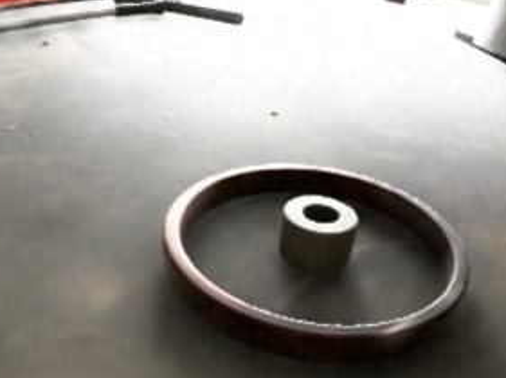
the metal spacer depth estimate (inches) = 4
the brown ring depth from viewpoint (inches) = 3
